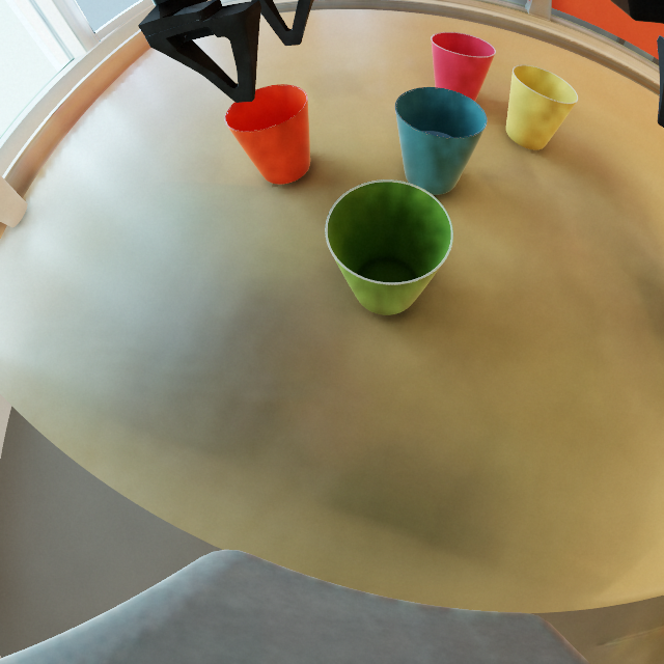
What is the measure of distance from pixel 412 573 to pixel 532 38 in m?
0.895

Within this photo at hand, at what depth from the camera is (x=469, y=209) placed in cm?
28.3

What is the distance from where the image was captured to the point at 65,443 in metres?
0.264

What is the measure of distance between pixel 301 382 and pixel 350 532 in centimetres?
12.4

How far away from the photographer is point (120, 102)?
1.533 ft

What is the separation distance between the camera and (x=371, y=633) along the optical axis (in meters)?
0.073

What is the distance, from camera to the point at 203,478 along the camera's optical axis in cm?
24.0

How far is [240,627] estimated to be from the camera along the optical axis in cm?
6.2

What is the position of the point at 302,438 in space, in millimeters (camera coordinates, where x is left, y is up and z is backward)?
(23, -81, -242)

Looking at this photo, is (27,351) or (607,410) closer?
(607,410)

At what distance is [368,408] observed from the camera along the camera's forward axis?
24.2 centimetres

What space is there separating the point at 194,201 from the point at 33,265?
314 millimetres

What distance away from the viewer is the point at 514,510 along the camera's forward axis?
20.3cm

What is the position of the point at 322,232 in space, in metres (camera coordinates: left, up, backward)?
(0.009, 0.091, -0.293)

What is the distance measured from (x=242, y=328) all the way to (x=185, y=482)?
14.4 cm

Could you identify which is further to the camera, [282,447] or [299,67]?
[299,67]

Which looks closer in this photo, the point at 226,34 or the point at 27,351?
the point at 226,34
